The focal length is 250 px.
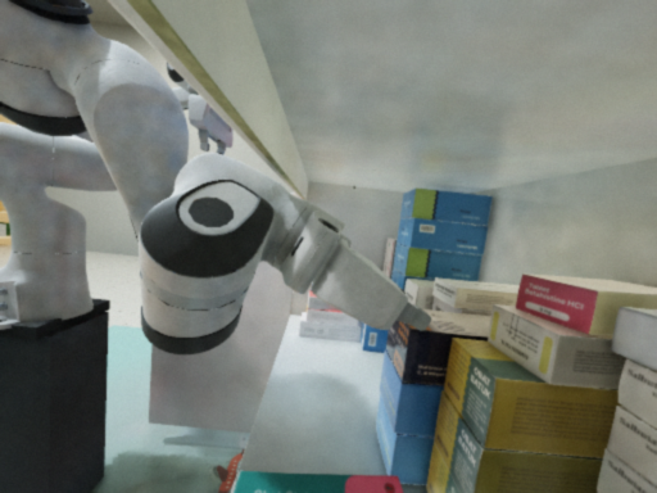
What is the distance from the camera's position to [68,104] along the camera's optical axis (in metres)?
0.353

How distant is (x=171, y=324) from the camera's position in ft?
0.735

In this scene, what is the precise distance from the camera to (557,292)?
0.717 feet

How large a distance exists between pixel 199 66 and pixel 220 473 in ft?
3.279

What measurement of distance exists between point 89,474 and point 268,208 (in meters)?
0.910

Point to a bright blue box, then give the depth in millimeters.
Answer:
[406,457], 285 millimeters

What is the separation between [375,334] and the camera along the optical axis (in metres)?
0.580

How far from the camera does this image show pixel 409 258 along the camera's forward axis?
547mm

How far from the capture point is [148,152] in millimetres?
298

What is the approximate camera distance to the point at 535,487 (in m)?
0.207

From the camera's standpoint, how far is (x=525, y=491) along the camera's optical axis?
207 mm

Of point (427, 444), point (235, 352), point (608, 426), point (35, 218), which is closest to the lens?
point (608, 426)

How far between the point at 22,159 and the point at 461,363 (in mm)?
789

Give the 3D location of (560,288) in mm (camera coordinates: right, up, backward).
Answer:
(198, -36, -217)

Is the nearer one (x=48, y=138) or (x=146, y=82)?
(x=146, y=82)

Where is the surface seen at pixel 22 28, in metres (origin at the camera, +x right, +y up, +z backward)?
(-0.342, 0.243, -0.283)

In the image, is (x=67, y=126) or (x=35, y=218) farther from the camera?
(x=35, y=218)

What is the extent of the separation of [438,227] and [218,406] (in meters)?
0.816
